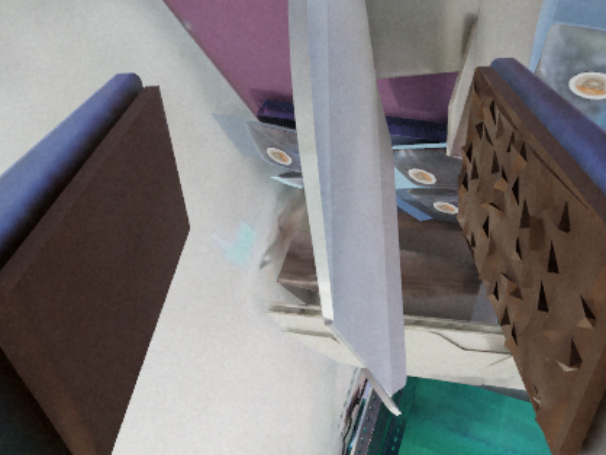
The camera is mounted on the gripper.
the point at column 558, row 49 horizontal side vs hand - right
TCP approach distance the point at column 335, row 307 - 4 centimeters
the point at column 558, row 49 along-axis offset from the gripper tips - 32 centimeters
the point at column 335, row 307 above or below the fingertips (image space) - below
